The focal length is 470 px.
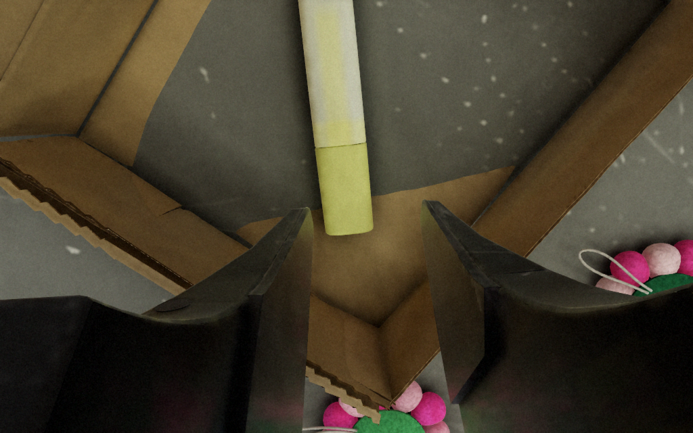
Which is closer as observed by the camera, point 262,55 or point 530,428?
point 530,428

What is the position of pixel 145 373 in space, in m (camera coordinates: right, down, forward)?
(-0.019, 0.015, 0.044)

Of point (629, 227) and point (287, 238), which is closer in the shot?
point (287, 238)

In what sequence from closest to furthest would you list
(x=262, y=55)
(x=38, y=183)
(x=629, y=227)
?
(x=38, y=183) < (x=262, y=55) < (x=629, y=227)

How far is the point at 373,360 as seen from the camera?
0.214m

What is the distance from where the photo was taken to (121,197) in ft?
0.648

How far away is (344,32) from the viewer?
0.199 m

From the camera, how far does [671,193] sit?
23.4cm

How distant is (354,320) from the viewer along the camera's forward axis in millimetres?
242

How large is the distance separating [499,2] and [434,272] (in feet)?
0.472

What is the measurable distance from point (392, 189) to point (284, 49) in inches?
3.28

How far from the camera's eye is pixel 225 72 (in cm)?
22.0

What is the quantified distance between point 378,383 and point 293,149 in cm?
11.4

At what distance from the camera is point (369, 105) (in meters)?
0.224

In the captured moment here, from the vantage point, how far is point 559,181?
7.49 inches

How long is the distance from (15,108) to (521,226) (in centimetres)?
20.1

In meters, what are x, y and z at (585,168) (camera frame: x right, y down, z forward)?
(0.091, -0.018, 0.180)

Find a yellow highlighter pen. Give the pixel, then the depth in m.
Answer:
[329, 76], 0.203 m
